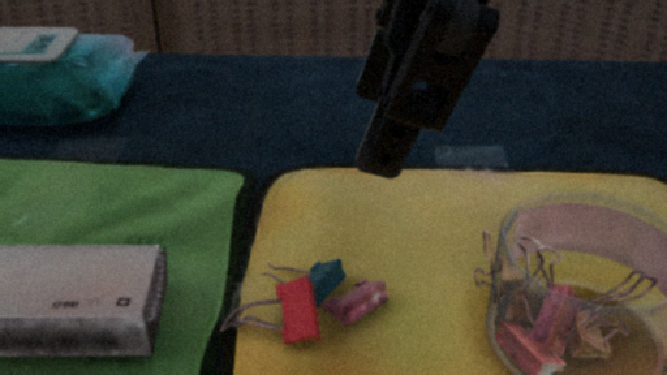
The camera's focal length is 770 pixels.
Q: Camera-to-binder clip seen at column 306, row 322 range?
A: ~402 mm
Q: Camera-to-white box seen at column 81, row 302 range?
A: ~393 mm
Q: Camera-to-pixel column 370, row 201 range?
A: ~515 mm
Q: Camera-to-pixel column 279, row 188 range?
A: ~527 mm
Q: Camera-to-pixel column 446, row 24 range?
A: ~278 mm
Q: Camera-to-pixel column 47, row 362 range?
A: ~396 mm
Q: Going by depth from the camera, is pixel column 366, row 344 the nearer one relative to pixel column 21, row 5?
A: yes
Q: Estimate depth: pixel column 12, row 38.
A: ~608 mm
